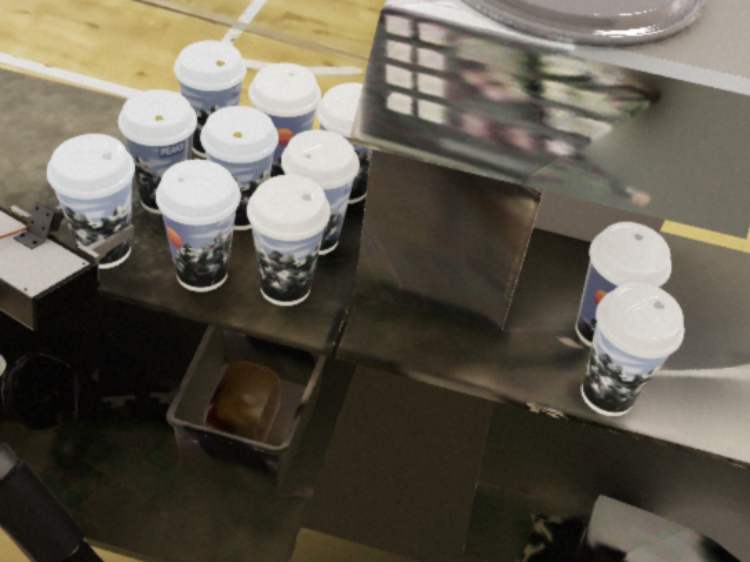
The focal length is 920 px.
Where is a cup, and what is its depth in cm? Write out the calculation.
Location: (88, 229)
Opposite edges: (66, 219), (130, 209)
Apparent size = sqrt((130 - 66)^2 + (219 - 209)^2) = 65 px
Actual size ≈ 7.0 cm
Depth = focal length * actual size / apparent size = 920 * 7.0 / 65 = 99.1 cm
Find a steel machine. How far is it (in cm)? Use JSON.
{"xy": [450, 84], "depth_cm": 81.5}
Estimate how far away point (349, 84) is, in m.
1.17
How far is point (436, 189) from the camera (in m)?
0.98
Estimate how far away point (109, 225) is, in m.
1.03
